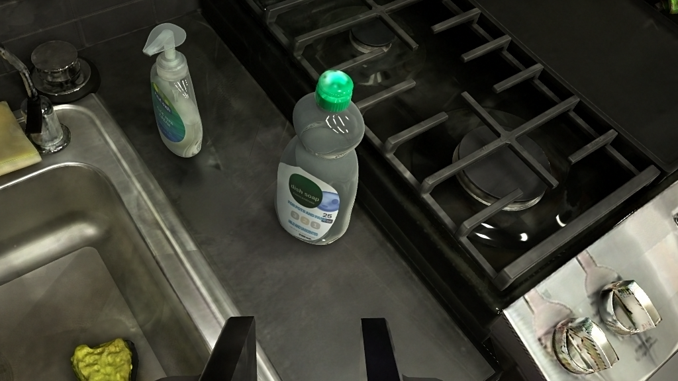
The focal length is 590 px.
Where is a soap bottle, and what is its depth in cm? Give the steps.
Pixel: (322, 179)
Opposite edges: (280, 160), (358, 178)
Size in the image = sqrt((358 - 280)**2 + (178 - 160)**2) = 80 px
Physical size ~ 7.8 cm
Depth = focal length * physical size / size in the image = 590 * 7.8 / 80 = 57.5 cm
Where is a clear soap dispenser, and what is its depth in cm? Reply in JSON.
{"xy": [175, 112], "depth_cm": 63.1}
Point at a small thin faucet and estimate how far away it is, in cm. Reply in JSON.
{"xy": [30, 126], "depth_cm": 61.3}
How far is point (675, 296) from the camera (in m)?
0.622
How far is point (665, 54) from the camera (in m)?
0.778
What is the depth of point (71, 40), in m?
0.754
